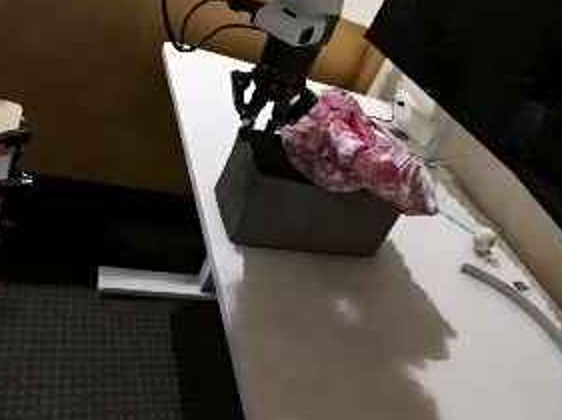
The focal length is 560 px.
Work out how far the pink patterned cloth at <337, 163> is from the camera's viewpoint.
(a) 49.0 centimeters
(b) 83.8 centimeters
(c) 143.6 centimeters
b
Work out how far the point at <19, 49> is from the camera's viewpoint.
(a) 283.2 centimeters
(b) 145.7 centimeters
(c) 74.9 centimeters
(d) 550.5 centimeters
b
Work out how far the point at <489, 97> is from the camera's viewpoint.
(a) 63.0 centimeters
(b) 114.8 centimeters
b
